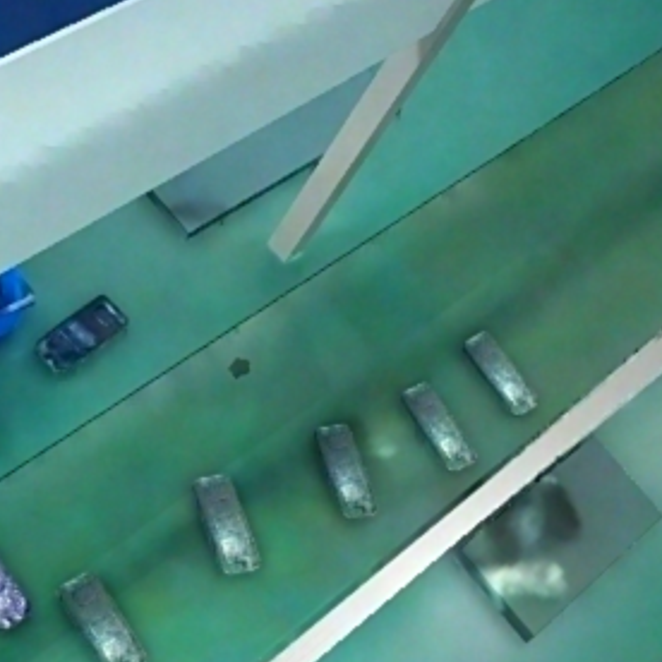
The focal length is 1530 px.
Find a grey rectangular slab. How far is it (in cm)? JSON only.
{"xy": [536, 576], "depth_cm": 180.2}
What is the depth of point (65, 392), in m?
1.677
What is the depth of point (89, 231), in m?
1.771
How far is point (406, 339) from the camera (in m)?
1.888
